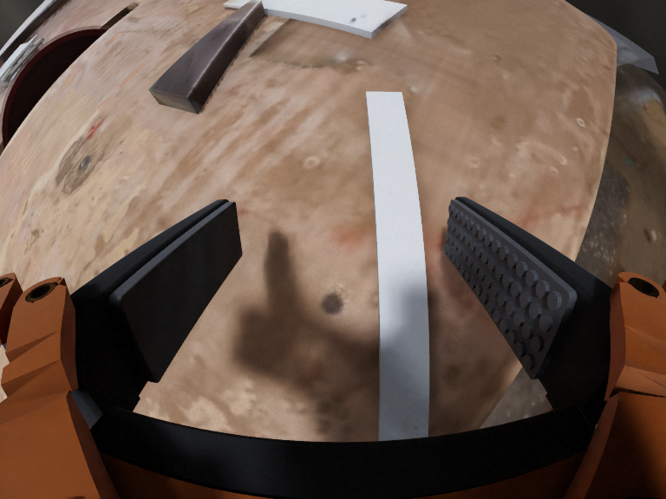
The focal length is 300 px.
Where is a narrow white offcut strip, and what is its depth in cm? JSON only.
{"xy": [401, 196], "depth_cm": 13.5}
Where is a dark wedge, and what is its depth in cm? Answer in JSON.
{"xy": [208, 64], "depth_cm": 15.6}
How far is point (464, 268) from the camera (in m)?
0.082
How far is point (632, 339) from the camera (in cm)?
1.9
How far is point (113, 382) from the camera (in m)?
0.037
